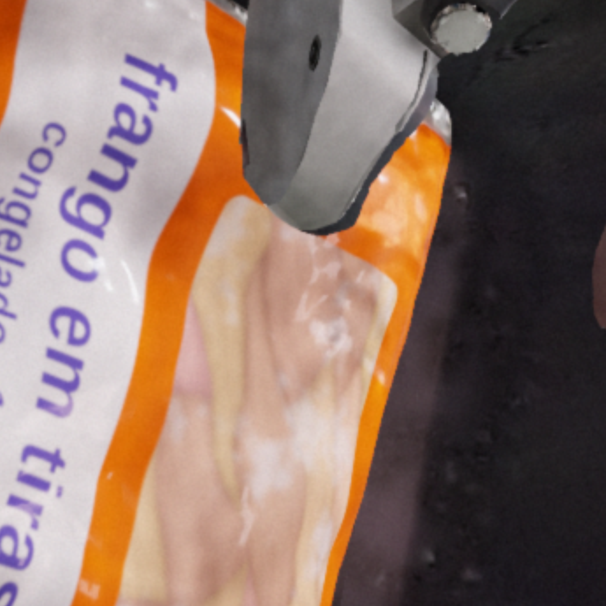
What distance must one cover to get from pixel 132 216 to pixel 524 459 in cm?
18.5

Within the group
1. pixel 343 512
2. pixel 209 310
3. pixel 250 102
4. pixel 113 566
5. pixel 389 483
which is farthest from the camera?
pixel 389 483

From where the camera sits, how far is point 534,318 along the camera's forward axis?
567mm

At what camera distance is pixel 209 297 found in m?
0.44

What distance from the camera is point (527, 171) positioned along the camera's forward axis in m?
0.57

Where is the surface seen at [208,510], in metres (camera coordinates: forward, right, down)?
(0.429, -0.024, 0.053)

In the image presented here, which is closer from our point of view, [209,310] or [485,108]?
[209,310]

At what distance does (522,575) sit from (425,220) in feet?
0.42

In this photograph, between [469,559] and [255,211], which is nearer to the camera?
[255,211]

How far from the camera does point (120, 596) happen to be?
16.31 inches

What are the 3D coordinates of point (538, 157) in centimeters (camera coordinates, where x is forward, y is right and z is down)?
(57.1, 8.1, -5.0)

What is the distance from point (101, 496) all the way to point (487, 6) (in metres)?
0.23

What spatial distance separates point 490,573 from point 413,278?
0.371ft

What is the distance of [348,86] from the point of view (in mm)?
217

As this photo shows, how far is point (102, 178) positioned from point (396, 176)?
9.9 cm

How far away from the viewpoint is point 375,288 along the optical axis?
47.8 cm

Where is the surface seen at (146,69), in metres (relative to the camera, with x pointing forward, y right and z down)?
(0.437, -0.041, -0.061)

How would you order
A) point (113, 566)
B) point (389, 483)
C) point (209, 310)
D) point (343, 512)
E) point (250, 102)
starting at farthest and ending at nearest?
point (389, 483) > point (343, 512) > point (209, 310) > point (113, 566) > point (250, 102)

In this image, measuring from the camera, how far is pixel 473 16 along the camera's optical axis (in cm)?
21.5

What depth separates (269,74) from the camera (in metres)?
0.25

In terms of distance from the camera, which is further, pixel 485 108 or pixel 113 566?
pixel 485 108

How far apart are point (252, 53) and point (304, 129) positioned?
4.3 centimetres

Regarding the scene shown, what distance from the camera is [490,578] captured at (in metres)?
0.55
